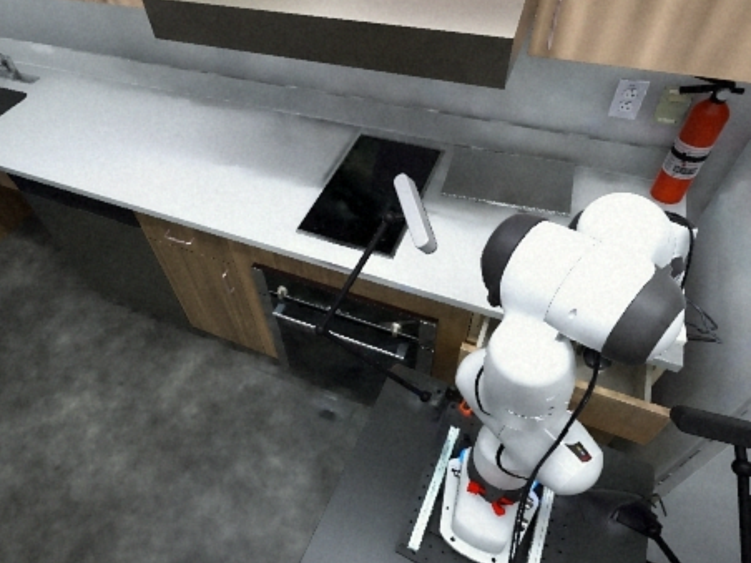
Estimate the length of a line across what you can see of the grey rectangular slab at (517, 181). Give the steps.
Real size ≈ 35.6 cm
Edges: (448, 170), (573, 190)
Size in the image = √((573 - 448)² + (190 - 170)²) = 127 px
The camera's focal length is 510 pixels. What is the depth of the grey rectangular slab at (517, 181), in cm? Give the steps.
Distance = focal length · real size / size in the image = 510 · 35.6 / 127 = 143.0 cm
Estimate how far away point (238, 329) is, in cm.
203.4
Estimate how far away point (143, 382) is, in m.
2.185
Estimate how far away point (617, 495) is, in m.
1.066
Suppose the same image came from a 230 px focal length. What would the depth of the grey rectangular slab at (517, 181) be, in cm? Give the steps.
Distance = focal length · real size / size in the image = 230 · 35.6 / 127 = 64.5 cm
